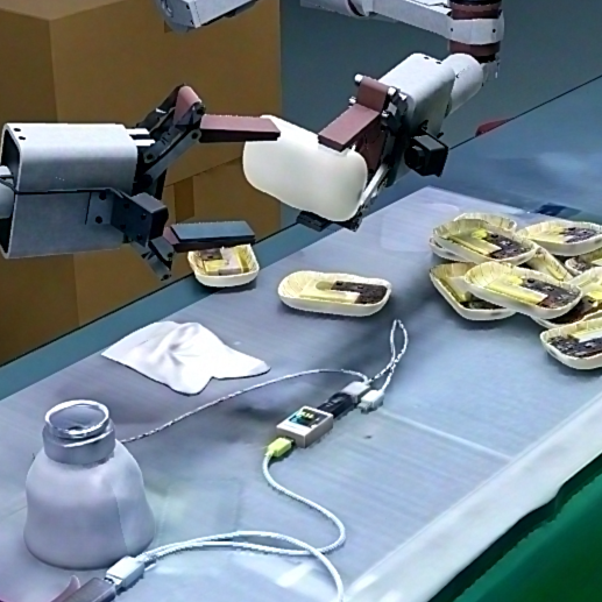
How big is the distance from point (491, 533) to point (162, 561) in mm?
220

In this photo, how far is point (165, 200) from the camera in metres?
2.79

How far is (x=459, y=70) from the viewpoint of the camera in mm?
1318

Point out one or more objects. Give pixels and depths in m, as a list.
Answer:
- white rounded bottle (85, 495): 0.984 m
- cream rounded tray (312, 174): 1.112 m
- white cloth (189, 358): 1.269 m
- small electronic display (296, 426): 1.145 m

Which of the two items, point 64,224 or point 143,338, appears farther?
point 143,338

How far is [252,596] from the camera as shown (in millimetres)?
974

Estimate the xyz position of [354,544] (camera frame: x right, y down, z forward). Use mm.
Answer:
(36, 162, 1026)

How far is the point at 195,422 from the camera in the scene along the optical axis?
1.18 metres

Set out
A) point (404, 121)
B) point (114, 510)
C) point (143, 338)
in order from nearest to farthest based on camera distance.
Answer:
point (114, 510) < point (404, 121) < point (143, 338)

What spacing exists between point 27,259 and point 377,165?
63.75 inches

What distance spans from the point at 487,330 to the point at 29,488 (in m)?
0.47

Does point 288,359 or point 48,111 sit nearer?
point 288,359

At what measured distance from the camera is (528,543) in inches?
41.12

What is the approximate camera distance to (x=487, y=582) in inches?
39.52

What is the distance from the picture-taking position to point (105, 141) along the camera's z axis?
3.311ft

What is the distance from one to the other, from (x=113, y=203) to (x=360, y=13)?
534 mm

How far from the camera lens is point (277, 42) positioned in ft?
9.53

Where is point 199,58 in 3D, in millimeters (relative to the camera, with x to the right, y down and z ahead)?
(-181, -433, 2753)
